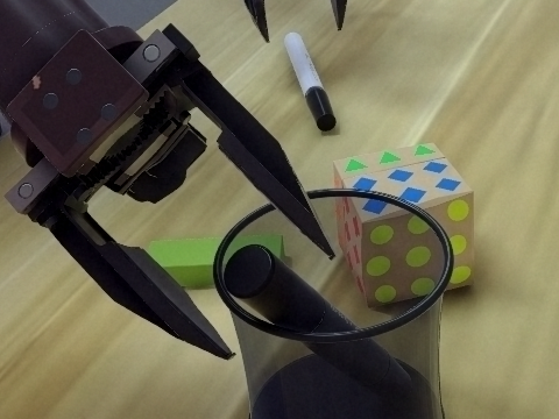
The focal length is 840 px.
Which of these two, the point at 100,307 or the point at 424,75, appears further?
the point at 424,75

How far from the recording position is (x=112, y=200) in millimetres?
522

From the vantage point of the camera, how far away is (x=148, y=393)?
1.263ft

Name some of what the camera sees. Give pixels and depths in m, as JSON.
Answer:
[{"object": "white marker pen", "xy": [308, 84], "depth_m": 0.593}]

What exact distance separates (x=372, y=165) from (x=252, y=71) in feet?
0.841

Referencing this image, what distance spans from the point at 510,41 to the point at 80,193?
0.466m

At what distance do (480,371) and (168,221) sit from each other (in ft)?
0.681

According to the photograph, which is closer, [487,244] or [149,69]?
[149,69]

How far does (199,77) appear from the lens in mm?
272

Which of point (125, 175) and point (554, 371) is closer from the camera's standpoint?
point (125, 175)

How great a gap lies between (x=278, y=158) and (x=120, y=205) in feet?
0.882

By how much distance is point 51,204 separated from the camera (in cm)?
26.9

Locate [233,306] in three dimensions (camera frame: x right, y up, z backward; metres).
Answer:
(-0.016, -0.034, -0.289)

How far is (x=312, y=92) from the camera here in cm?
57.9

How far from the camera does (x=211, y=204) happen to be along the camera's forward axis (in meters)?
0.508

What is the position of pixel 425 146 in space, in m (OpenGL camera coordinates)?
(0.075, 0.033, -0.434)

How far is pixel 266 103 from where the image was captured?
1.994 feet

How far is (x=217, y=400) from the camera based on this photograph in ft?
1.238
